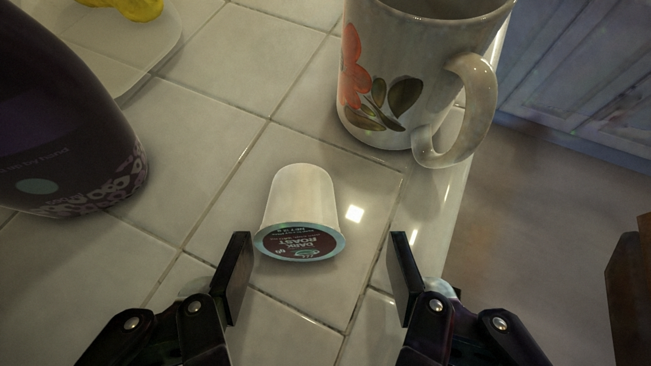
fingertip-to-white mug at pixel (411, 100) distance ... 9 centimeters.
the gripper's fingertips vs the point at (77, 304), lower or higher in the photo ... Higher.
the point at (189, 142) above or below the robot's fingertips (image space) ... Above.
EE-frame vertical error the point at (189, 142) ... 2 centimeters up.
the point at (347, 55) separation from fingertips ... 10 centimeters.
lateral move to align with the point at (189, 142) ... 10 centimeters left.
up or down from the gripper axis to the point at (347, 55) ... Up.
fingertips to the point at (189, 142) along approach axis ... 8 centimeters.
